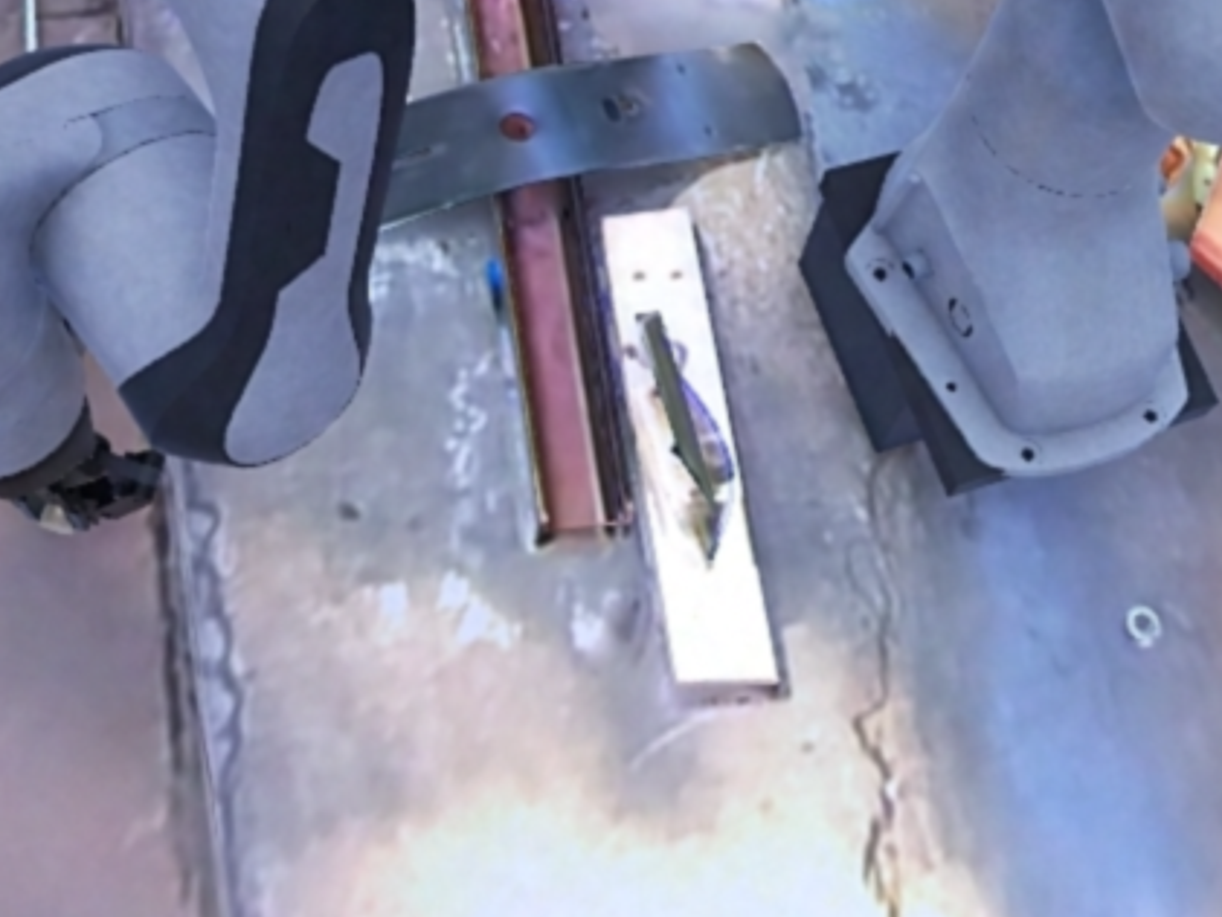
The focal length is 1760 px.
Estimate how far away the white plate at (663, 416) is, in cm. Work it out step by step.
Actual size: about 31.4 cm
Opposite edges: (635, 212), (727, 684)
Size in the image = sqrt((727 - 635)^2 + (684 - 212)^2) = 481 px
Depth = focal length * actual size / size in the image = 1760 * 31.4 / 481 = 114.9 cm
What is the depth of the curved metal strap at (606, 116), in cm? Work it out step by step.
Actual size: about 26.1 cm
Opposite edges: (412, 159), (786, 77)
Size in the image = sqrt((786 - 412)^2 + (159 - 77)^2) = 383 px
Depth = focal length * actual size / size in the image = 1760 * 26.1 / 383 = 119.9 cm
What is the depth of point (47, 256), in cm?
68.1
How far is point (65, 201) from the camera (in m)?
0.672
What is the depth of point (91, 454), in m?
0.840
